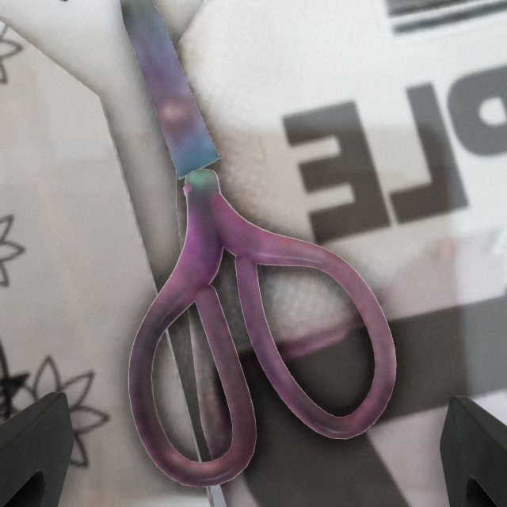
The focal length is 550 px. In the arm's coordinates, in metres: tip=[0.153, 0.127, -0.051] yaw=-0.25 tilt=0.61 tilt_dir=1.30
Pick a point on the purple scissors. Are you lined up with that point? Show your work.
Purple scissors: pixel (259, 245)
Where the gripper would land, going straight down: (255, 402)
Gap right in the image ≈ 0.000 m
Gap up in the image ≈ 0.036 m
Image right, in the arm's axes = (cos(yaw), sin(yaw)) = (cos(-0.25), sin(-0.25)) = (0.969, -0.247)
Image up, in the arm's axes = (-sin(yaw), cos(yaw)) = (0.247, 0.969)
Move = gap right * image right + gap up * image up = 0.000 * (0.969, -0.247) + 0.036 * (0.247, 0.969) = (0.009, 0.035) m
Goal = tip + move = (0.153, 0.127) + (0.009, 0.035) = (0.162, 0.162) m
Distance to move = sqrt(0.009^2 + 0.035^2) = 0.036 m
Lined up (within 0.02 m)? 0.036 >= 0.02, so no
